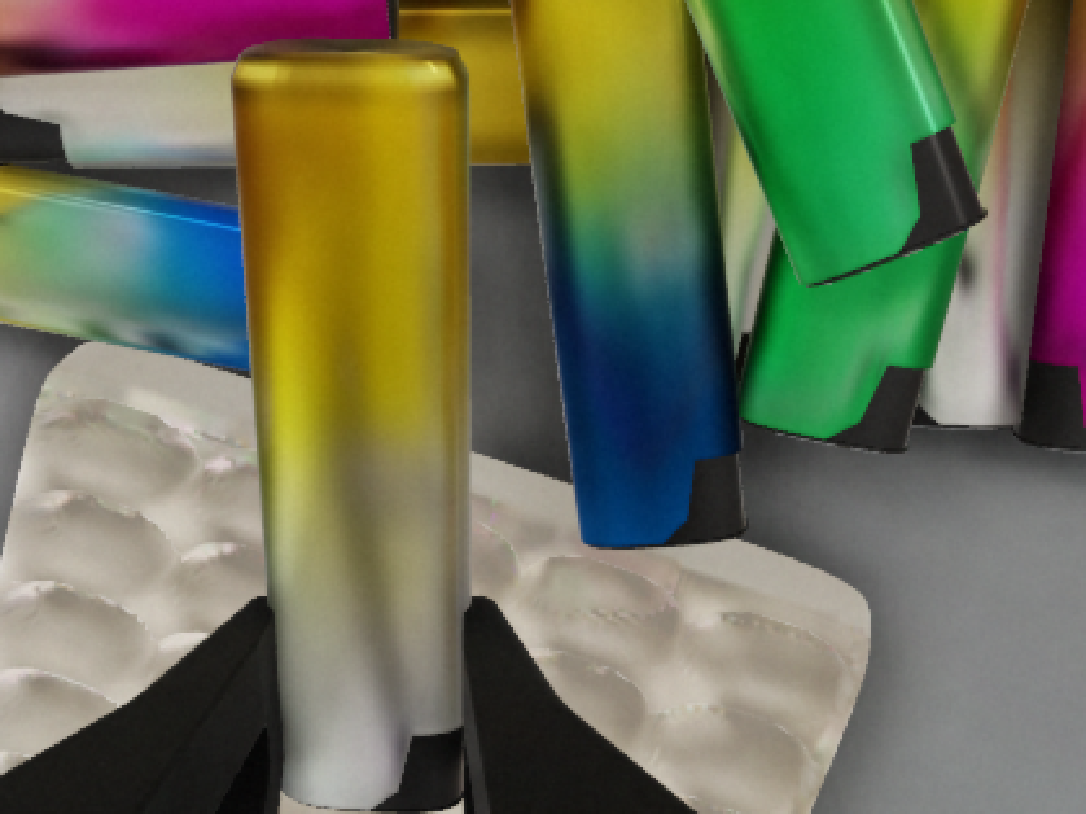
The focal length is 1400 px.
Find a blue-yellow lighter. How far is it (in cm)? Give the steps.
Pixel: (628, 395)
Endpoints: (536, 207), (717, 183)
Size in the image = sqrt((717 - 536)^2 + (207 - 183)^2) = 183 px
Real size: about 2.1 cm
Depth = focal length * real size / size in the image = 1400 * 2.1 / 183 = 16.1 cm
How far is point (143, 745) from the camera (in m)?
0.105
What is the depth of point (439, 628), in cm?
14.1
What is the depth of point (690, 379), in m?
0.162
